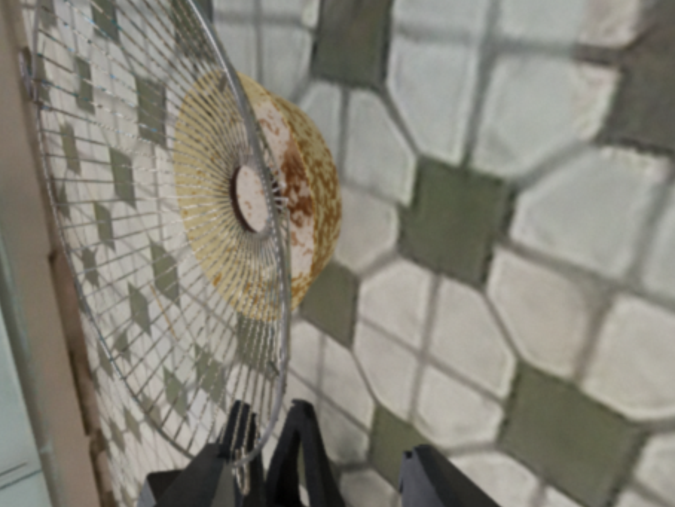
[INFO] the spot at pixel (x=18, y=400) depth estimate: 597 millimetres
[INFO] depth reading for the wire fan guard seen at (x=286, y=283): 144 millimetres
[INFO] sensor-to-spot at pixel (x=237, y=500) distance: 228 millimetres
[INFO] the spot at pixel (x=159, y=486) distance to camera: 300 millimetres
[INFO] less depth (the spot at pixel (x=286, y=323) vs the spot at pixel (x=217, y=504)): the spot at pixel (x=217, y=504)
